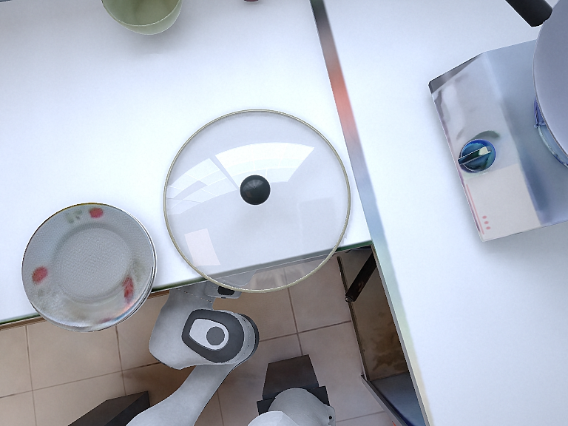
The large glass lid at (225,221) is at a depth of 66.0 cm.
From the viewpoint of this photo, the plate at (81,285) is 65.7 cm away.
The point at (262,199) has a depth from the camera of 62.9 cm.
